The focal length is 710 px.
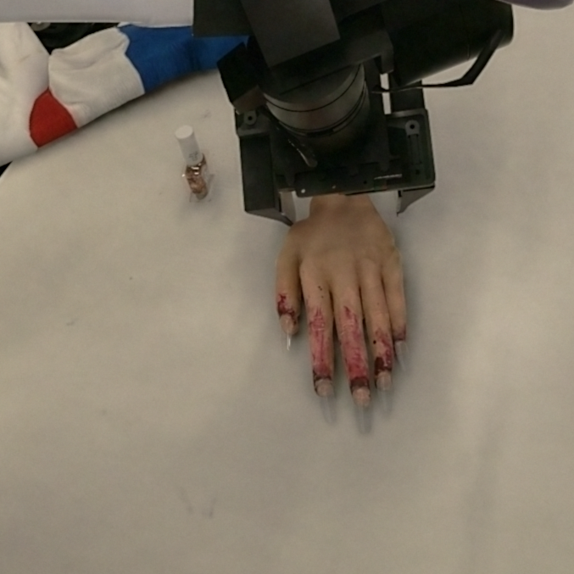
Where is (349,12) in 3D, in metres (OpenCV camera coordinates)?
(0.029, -0.127, 0.329)

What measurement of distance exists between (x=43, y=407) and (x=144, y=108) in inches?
12.90

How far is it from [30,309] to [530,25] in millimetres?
520

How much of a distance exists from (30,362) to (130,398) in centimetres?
9.1

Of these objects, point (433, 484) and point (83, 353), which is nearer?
point (433, 484)

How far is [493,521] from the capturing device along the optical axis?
0.417m

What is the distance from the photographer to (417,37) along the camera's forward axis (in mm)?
346

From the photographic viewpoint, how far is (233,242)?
22.48 inches

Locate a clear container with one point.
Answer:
(200, 189)

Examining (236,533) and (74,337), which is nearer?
(236,533)

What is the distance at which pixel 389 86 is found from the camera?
477 mm

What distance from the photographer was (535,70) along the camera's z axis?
0.641 m

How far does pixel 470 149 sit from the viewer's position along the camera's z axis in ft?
1.952

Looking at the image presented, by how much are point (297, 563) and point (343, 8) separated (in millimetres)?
301

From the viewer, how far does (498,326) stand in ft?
1.616

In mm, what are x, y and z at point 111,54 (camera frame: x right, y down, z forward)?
(-168, -223, 670)

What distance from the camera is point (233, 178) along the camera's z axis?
0.616m

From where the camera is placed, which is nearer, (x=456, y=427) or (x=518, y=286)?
(x=456, y=427)
